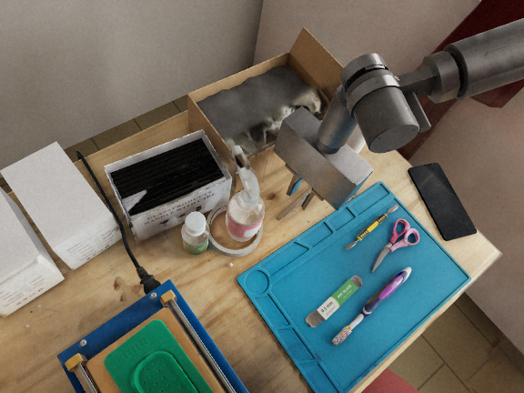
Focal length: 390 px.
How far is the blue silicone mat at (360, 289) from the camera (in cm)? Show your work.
Actual span ≈ 24.2 cm
Edge pixels: (315, 223), (399, 345)
Span in the image = √((399 - 315)² + (345 - 223)²) = 148 px
Distance = focal length × actual span / span in the image = 390 × 24.2 / 148 = 63.8 cm
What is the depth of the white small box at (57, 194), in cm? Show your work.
Actual span ≈ 18.9 cm
Edge pixels: (30, 154), (97, 254)
Span in the image = √((97 - 30)² + (254 - 154)²) = 120 px
Distance = focal length × actual span / span in the image = 390 × 18.9 / 120 = 61.4 cm
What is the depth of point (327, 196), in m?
0.602
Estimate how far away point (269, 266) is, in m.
0.671
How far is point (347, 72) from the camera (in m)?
0.428
